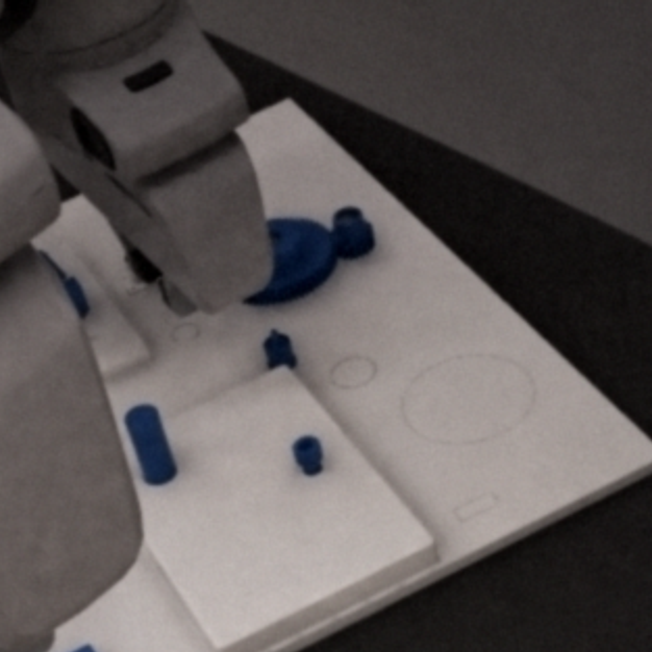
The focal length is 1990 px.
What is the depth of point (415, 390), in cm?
94.4
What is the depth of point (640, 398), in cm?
91.1
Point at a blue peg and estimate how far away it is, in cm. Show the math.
Pixel: (138, 430)
Edge pixels: (137, 406), (164, 485)
Apparent size = √((164 - 137)² + (485 - 406)²) = 83 px
Real size ≈ 4.0 cm
Depth = focal length × real size / apparent size = 1990 × 4.0 / 83 = 95.9 cm
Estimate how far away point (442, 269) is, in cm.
100.4
